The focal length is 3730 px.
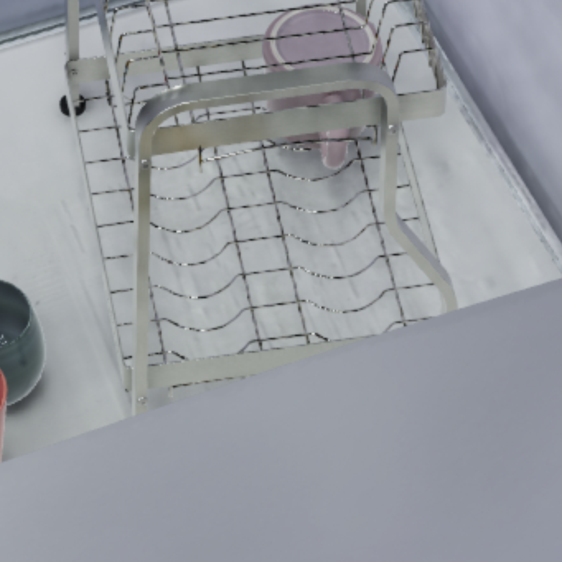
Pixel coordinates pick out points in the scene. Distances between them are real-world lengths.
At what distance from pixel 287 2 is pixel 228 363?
19.74 inches

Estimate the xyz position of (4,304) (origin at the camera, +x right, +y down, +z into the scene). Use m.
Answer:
(-0.234, 0.020, 3.158)

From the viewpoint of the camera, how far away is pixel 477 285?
3.244 metres

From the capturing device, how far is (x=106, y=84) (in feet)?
10.920

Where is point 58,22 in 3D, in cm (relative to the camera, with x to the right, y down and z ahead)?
(-20.9, -24.3, 350.5)

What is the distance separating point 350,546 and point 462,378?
5.32 inches

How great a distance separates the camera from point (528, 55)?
3275 millimetres

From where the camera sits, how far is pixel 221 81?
9.247 feet

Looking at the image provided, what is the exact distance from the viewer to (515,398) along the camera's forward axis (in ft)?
6.735

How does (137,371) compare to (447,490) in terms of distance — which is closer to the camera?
(447,490)

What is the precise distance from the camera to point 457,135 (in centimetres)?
336.0

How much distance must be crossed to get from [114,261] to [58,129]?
166 mm

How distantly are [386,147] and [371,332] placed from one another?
352mm

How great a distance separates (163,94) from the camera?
2815 mm

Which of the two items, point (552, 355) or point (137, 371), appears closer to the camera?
point (552, 355)

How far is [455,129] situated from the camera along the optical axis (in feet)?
11.041

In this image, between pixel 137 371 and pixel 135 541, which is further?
pixel 137 371
